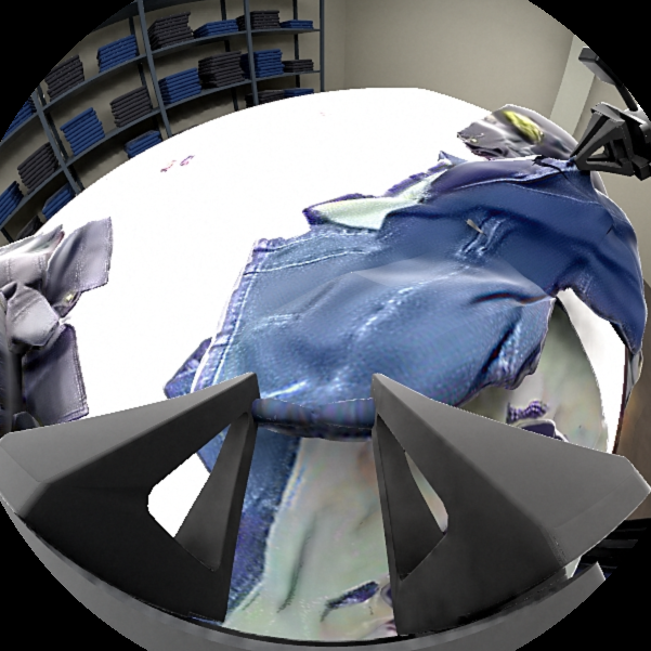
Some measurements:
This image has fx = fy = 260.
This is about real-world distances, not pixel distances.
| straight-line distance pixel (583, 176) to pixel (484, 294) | 9.9 inches |
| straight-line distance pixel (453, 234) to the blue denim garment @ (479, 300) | 4.9 inches |
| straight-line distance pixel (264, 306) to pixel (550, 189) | 12.2 inches |
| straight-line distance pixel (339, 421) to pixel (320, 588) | 5.8 inches |
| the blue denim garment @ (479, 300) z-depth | 4.9 inches |
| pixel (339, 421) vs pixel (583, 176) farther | pixel (583, 176) |
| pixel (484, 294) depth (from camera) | 5.1 inches |
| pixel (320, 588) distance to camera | 4.3 inches |
